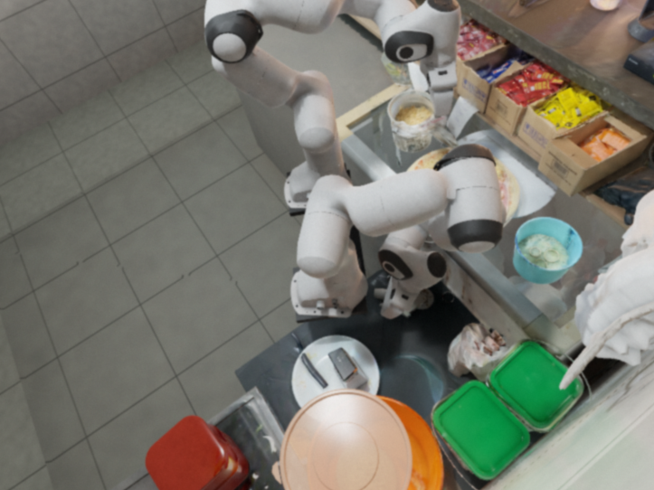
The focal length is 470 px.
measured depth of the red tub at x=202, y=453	40.4 inches.
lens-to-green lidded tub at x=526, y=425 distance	46.2 inches.
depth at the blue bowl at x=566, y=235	50.0 inches.
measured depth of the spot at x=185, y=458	40.4 inches.
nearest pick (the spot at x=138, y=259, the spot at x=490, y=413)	The spot at x=490, y=413.
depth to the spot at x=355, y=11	43.5 inches.
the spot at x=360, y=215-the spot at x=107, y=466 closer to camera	The spot at x=360, y=215.
